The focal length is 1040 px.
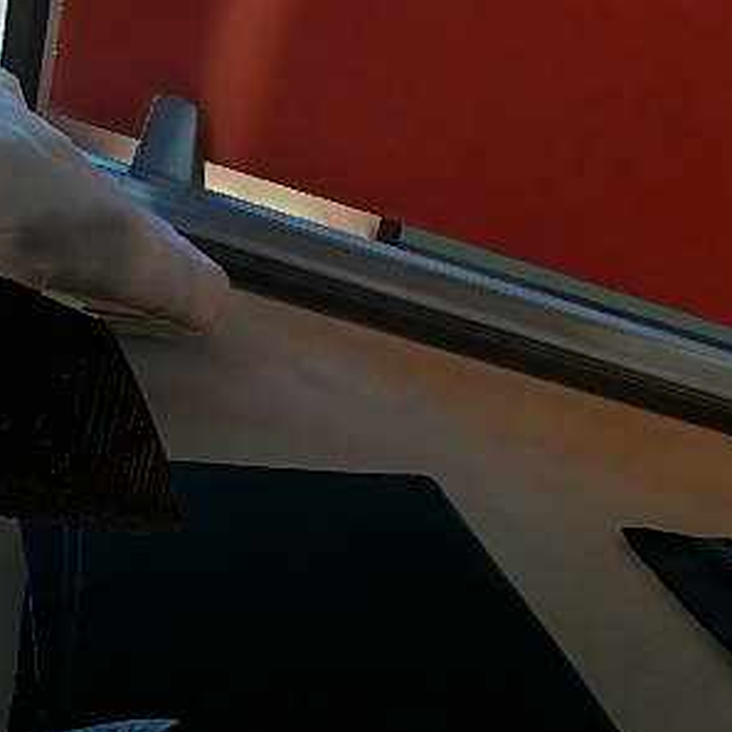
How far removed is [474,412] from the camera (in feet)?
2.273

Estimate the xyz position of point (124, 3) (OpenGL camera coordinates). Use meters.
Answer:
(-0.175, 0.266, -0.878)

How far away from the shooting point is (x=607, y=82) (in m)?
0.854

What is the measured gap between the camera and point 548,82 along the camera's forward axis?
859 millimetres

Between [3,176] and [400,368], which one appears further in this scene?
[400,368]

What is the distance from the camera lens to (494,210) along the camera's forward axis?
2.897 ft

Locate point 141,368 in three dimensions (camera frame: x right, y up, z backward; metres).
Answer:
(-0.118, -0.004, -0.594)

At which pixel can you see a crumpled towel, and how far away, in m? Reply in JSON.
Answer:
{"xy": [205, 311], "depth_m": 0.656}

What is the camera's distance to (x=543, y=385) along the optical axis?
0.832 metres

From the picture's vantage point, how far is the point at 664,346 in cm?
86.7

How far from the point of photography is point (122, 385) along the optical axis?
0.172m

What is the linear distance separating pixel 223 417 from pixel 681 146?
0.495m

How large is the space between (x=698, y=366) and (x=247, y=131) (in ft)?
1.350

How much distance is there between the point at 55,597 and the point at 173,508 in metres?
0.125

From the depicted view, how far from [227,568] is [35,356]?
190 mm

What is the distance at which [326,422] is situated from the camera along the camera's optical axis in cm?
58.7
